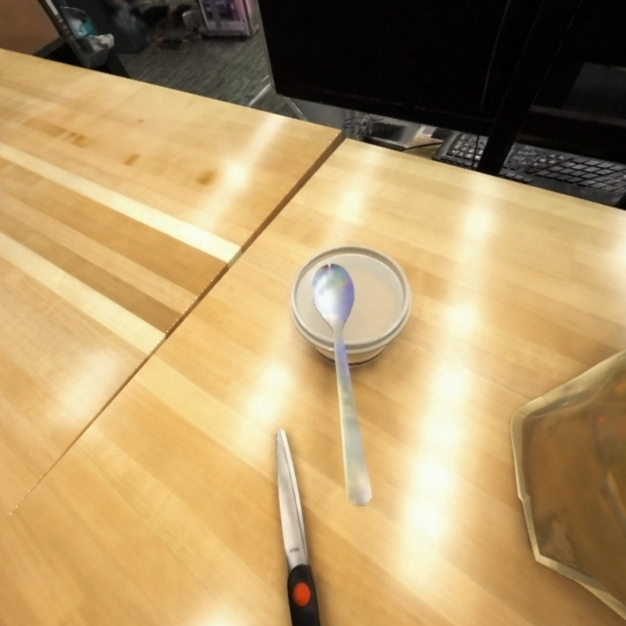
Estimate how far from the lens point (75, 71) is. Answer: 0.648 m
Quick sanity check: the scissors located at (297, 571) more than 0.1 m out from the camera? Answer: yes
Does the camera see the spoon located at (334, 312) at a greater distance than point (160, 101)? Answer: no
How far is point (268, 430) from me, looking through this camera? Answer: 0.250 m
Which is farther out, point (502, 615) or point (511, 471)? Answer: point (511, 471)
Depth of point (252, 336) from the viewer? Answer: 0.294 m
